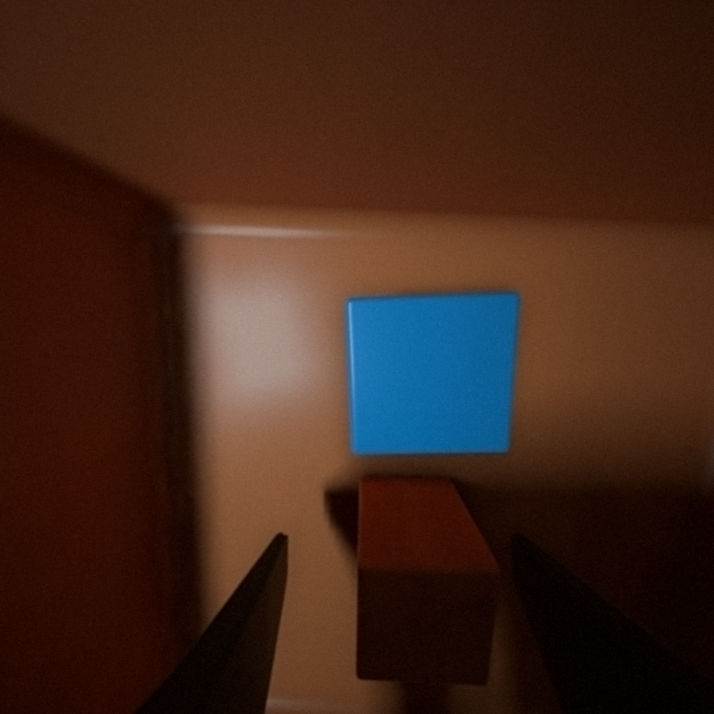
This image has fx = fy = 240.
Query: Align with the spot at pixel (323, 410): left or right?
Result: left
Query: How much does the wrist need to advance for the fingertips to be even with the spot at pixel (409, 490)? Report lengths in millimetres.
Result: approx. 9 mm
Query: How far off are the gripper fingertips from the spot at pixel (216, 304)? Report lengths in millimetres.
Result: approx. 87 mm
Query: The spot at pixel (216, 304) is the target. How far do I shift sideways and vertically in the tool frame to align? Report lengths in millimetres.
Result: left by 54 mm and up by 68 mm
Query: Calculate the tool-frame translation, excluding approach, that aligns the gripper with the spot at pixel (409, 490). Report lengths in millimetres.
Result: right by 5 mm and up by 12 mm
